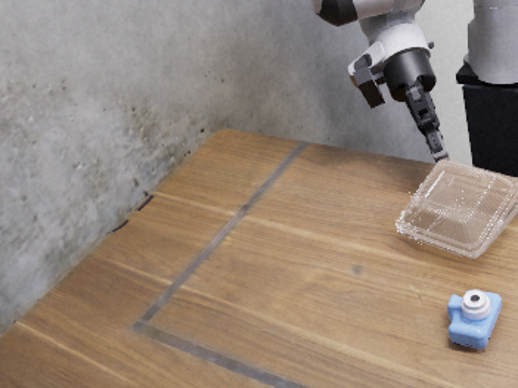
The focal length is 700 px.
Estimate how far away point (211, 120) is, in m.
1.43
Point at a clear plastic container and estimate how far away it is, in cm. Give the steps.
Pixel: (468, 211)
Edge pixels: (433, 246), (490, 171)
Size in pixels = √((490 - 433)² + (246 - 171)²) = 94 px
Physical size ≈ 13.1 cm
Distance = focal length × physical size / size in pixels = 700 × 13.1 / 94 = 97.6 cm
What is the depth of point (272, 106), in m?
1.57
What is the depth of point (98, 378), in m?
1.02
